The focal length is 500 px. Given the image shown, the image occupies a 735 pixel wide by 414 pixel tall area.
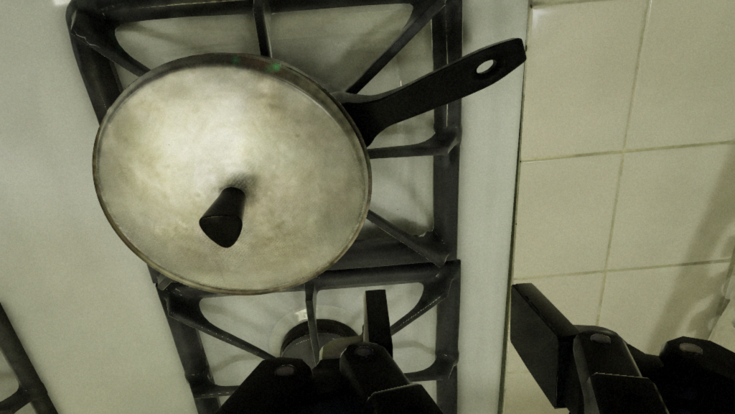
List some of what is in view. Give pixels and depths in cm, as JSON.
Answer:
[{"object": "silver pot lid", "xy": [207, 173], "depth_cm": 28.0}]

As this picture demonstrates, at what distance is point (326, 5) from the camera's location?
0.335m

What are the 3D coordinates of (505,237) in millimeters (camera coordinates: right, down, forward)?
(117, 26, 428)

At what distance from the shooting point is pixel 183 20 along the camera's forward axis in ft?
1.119

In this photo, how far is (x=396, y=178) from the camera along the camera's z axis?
16.97 inches

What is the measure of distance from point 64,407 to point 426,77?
1.600ft

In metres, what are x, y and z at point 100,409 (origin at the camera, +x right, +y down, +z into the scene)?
(-0.270, 0.205, 0.511)

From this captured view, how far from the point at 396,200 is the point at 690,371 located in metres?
0.337

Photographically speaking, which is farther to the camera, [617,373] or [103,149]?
[103,149]

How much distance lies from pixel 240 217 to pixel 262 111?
0.056 metres

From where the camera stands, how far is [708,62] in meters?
0.360

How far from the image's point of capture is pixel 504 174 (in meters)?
0.400

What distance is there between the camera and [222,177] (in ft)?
0.926

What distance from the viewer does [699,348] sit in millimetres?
115

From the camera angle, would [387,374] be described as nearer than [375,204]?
Yes

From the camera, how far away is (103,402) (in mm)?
506

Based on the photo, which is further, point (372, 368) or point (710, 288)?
point (710, 288)

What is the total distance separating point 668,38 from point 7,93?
1.531 feet
